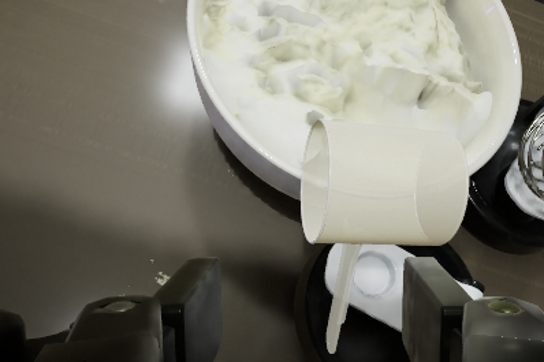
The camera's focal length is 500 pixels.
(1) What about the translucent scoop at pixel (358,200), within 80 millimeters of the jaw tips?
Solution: yes
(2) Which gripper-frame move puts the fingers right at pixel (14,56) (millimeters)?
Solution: 158 millimeters to the left; 80 millimeters up; 155 millimeters forward
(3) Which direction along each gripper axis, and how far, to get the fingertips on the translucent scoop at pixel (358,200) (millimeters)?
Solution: 15 millimeters to the right; 18 millimeters up; 43 millimeters forward
